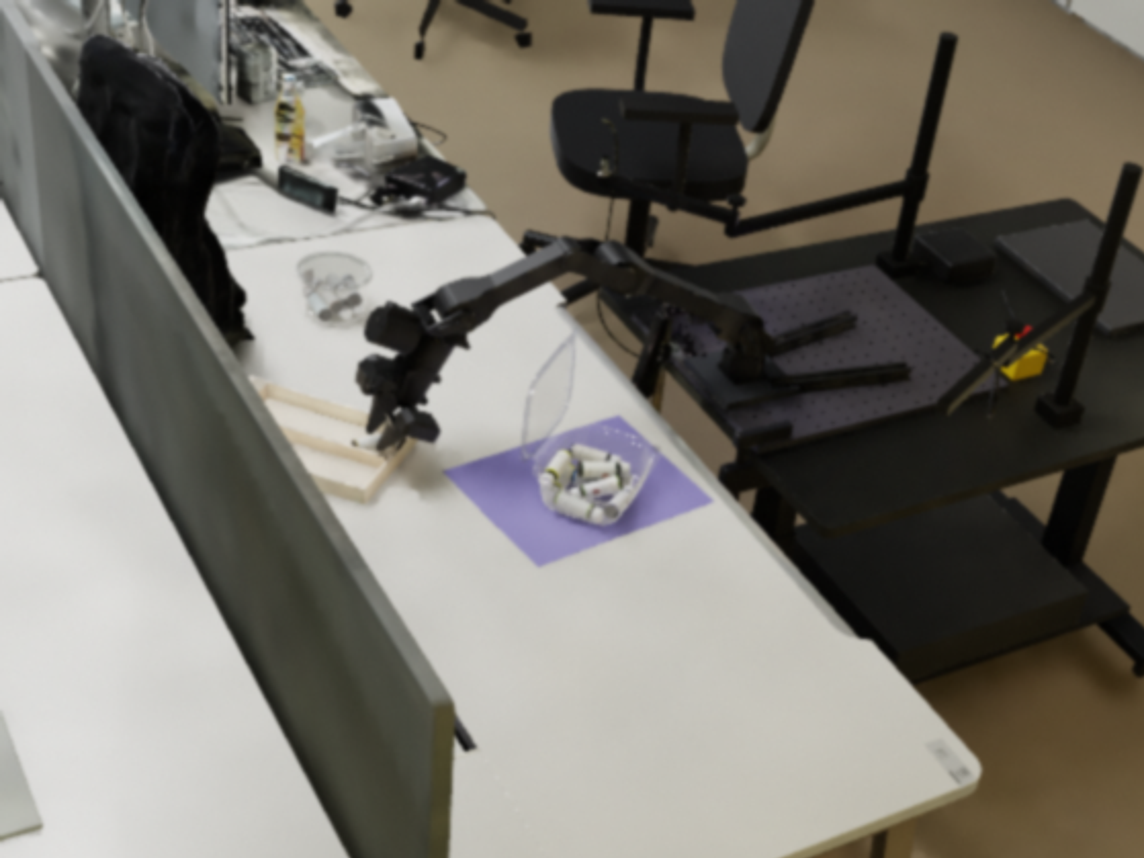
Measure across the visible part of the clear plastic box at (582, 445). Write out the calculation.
Real span ~ 22.4 cm
Endpoints: (534, 380), (626, 503)
Span in the image = sqrt((626 - 534)**2 + (503 - 380)**2) = 154 px
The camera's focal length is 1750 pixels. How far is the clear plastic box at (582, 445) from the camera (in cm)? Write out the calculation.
Distance = focal length * real span / span in the image = 1750 * 22.4 / 154 = 254.5 cm
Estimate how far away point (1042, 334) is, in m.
2.746
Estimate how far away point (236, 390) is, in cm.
207.6
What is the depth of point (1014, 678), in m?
3.587
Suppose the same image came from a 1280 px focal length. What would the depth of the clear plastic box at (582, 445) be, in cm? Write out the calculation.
Distance = focal length * real span / span in the image = 1280 * 22.4 / 154 = 186.2 cm
